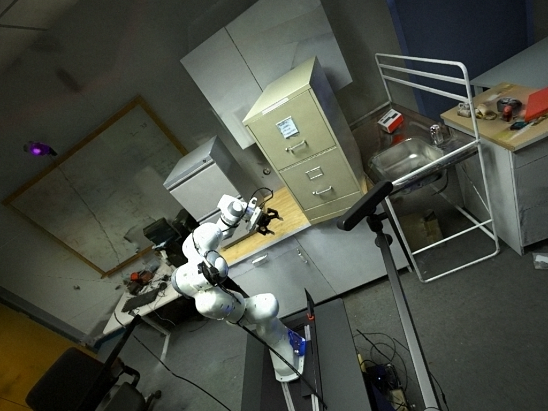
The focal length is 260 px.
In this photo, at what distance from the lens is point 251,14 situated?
5.572ft

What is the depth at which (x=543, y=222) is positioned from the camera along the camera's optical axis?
1.571 m

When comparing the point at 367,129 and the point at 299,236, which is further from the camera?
the point at 367,129

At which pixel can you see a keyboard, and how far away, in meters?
(136, 301), 2.590 meters

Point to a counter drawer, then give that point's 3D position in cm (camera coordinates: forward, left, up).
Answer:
(234, 269), at (195.7, 29.8, -48.2)

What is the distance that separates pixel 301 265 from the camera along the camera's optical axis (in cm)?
196.5

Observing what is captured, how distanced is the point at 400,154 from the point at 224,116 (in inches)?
52.58

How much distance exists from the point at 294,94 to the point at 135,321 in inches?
48.85

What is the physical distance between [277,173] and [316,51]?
0.995 meters

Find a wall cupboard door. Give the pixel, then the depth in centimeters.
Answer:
(210, 71), 185.0 centimeters

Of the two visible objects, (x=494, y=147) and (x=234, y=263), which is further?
(x=234, y=263)

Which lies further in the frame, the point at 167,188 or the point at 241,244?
the point at 241,244

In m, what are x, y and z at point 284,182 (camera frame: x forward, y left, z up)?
(1.522, -0.061, 0.135)

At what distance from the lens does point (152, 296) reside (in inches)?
98.01

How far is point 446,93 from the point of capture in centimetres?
143.6

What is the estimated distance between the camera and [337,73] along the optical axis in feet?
6.274

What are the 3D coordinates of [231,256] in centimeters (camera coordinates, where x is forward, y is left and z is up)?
(193.6, 31.4, -37.8)

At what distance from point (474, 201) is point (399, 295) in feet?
6.422

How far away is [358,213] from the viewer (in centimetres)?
61.9

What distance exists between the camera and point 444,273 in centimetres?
191.0
